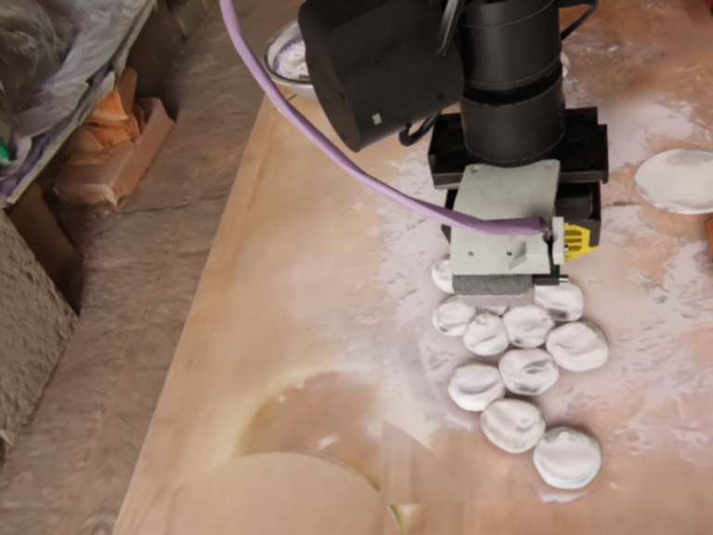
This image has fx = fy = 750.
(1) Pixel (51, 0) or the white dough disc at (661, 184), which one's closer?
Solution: The white dough disc at (661, 184)
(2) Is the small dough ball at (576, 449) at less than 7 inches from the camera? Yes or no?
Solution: No
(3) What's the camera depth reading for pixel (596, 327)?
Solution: 17.3 inches
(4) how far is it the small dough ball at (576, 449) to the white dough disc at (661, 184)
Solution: 9.0 inches
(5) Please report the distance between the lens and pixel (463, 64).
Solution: 14.3 inches
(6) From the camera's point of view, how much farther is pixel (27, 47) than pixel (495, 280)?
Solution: 23.6 inches
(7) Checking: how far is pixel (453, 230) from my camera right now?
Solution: 15.8 inches
